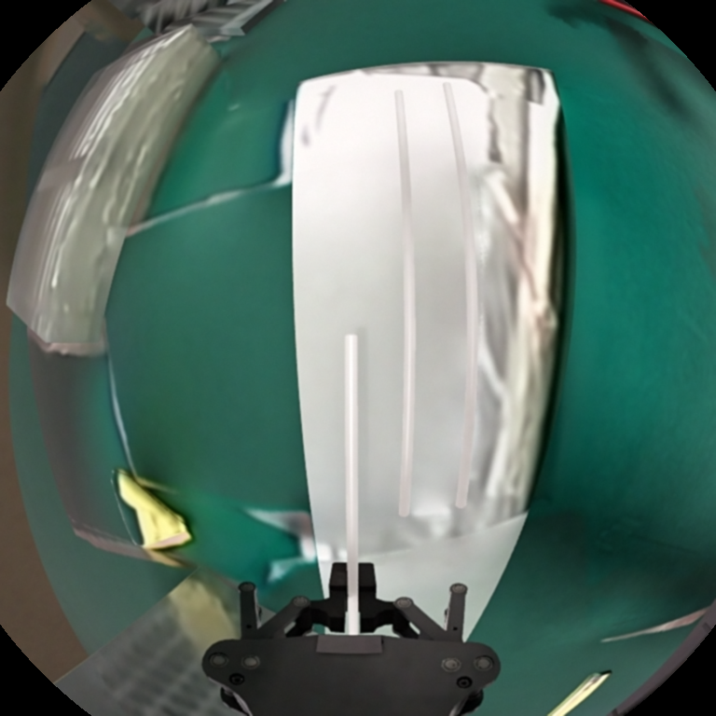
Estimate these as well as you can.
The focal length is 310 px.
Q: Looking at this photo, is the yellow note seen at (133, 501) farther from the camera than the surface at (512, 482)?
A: Yes
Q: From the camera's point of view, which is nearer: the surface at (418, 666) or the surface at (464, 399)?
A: The surface at (418, 666)
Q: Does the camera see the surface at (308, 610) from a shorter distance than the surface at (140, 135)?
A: Yes
